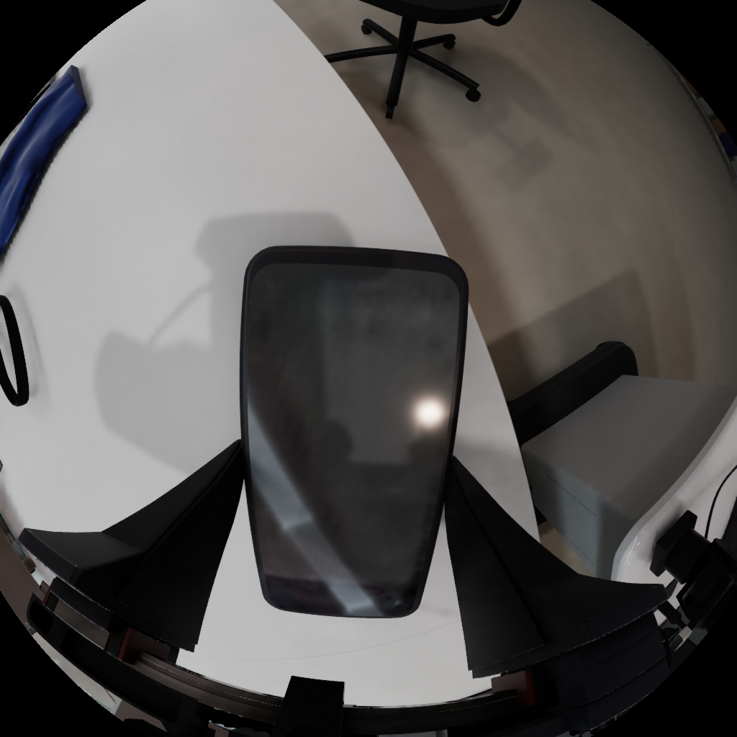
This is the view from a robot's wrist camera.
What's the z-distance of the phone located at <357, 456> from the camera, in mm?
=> approx. 96 mm
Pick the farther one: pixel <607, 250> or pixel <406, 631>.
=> pixel <607, 250>
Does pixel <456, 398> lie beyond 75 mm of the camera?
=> yes
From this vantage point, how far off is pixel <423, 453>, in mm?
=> approx. 97 mm
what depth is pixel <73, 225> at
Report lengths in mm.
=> approx. 124 mm
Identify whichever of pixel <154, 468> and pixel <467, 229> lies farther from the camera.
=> pixel <467, 229>
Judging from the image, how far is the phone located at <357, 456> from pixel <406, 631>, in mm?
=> approx. 215 mm
